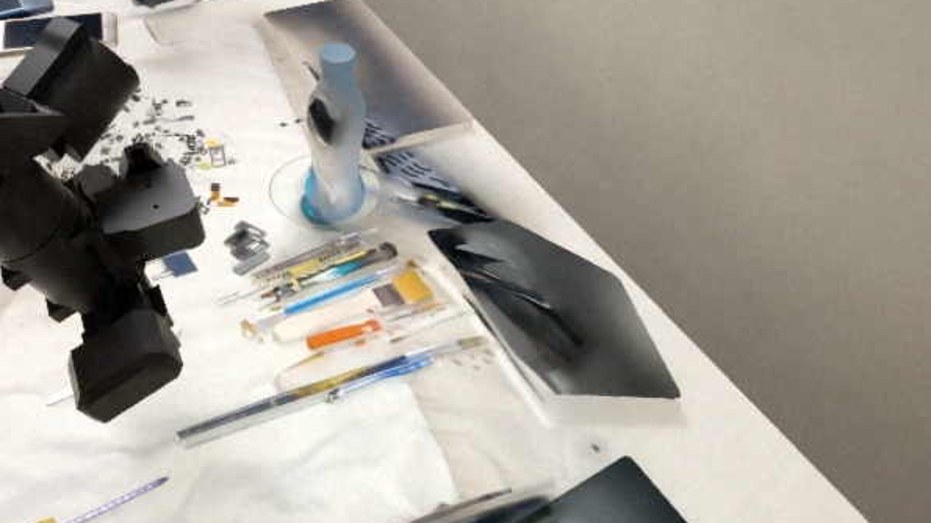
Prompt: I'd like to know the width of the blue liquid bottle near (345, 113).
Response: About 2 inches.

Prompt: Give me the direct distance from the black angular sheet near (559, 321) to the blue liquid bottle near (345, 113).
Response: About 10 inches.

Prompt: Compute the depth of the black angular sheet near (559, 321) in camera coordinates.
Response: About 29 inches.

